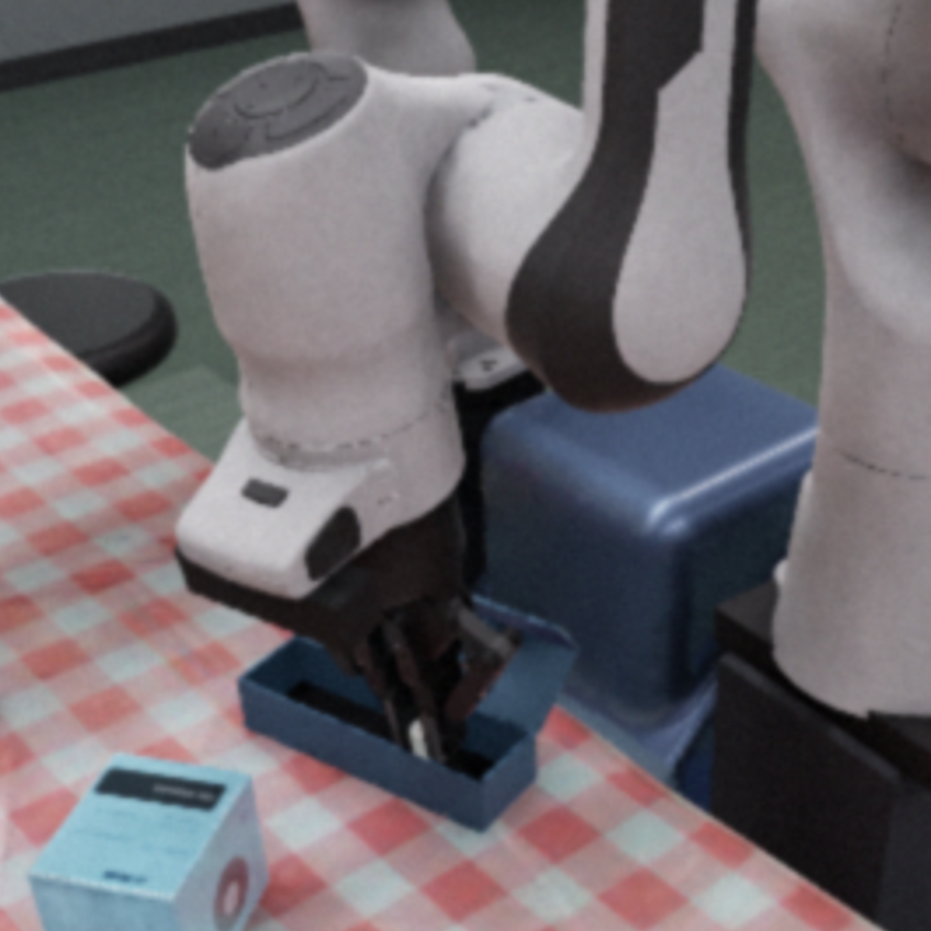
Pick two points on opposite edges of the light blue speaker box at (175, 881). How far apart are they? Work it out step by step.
Real span ≈ 10.5 cm
Endpoints: (38, 856), (258, 897)
Span in the image = √((258 − 38)² + (897 − 856)²) = 224 px
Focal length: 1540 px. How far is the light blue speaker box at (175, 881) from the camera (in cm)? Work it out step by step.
Distance from the camera = focal length × real span / span in the image = 1540 × 10.5 / 224 = 72.2 cm
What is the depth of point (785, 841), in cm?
90.6
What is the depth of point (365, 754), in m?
0.787
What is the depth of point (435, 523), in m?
0.673
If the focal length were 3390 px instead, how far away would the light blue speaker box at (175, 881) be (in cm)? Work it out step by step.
Distance from the camera = focal length × real span / span in the image = 3390 × 10.5 / 224 = 158.9 cm
